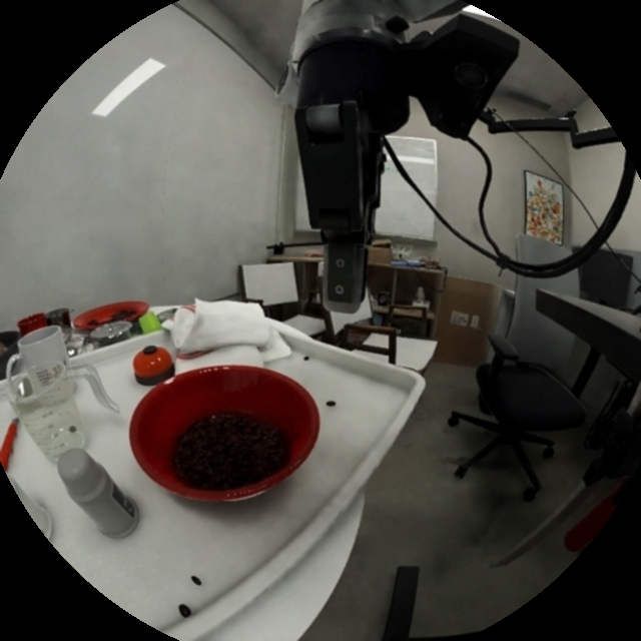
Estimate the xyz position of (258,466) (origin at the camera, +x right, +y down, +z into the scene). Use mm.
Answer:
(-50, 118, 167)

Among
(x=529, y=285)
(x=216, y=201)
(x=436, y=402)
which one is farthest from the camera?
(x=436, y=402)

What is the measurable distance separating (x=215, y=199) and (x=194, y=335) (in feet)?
4.090

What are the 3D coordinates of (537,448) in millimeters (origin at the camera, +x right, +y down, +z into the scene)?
(1270, 748, 858)

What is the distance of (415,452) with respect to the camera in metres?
1.016

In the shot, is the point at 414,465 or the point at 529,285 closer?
the point at 529,285

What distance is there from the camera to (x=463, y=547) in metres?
0.486

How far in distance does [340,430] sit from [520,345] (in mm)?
1057

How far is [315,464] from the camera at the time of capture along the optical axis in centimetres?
19.3

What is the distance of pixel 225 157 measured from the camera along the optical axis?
120.2 cm

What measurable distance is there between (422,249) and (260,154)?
4.978ft

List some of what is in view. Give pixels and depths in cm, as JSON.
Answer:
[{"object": "red bowl", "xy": [299, 410], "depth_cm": 20.7}, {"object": "grey shaker", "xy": [116, 501], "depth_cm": 8.8}, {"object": "white red striped towel", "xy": [216, 333], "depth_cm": 37.3}, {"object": "office chair", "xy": [519, 395], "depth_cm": 69.7}, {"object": "clear plastic measuring cup", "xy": [60, 391], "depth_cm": 11.9}]

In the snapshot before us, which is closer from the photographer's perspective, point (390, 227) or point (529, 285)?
point (529, 285)

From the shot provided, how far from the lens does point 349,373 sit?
14.06 inches

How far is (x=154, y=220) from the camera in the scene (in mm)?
867

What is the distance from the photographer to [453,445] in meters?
1.031

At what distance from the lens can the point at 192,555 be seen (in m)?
0.091

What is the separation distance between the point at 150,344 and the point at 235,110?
1.648 m
